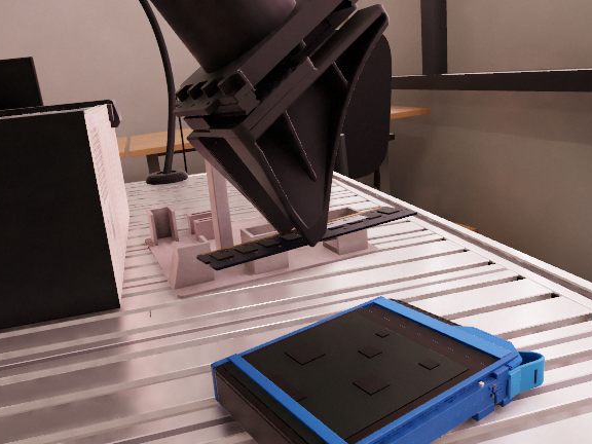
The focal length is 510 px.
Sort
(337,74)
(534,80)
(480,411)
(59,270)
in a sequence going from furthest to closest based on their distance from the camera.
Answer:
(534,80)
(59,270)
(480,411)
(337,74)

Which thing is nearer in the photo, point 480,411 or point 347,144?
point 480,411

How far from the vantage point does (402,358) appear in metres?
0.299

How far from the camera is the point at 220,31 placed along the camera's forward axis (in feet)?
0.762

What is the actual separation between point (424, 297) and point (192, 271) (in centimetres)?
21.2

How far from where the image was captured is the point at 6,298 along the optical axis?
16.76 inches

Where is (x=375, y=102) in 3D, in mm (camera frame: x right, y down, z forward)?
(296, -447, 1942)

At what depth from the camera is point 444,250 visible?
540 millimetres

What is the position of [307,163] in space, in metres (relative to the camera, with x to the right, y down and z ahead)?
(0.006, -0.029, 0.260)

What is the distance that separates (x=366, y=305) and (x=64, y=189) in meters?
0.262

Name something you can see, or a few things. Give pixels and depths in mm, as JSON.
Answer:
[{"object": "hard drive", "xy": [307, 374], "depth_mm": 289}, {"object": "memory module", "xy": [262, 250], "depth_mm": 275}]

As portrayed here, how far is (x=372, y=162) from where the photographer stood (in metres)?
2.040

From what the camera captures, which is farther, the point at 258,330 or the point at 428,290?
the point at 428,290

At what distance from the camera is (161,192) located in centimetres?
93.1

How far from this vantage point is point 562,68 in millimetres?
1923

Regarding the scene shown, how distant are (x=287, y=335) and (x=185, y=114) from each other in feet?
0.517

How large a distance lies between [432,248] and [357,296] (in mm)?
140

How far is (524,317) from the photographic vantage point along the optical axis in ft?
1.292
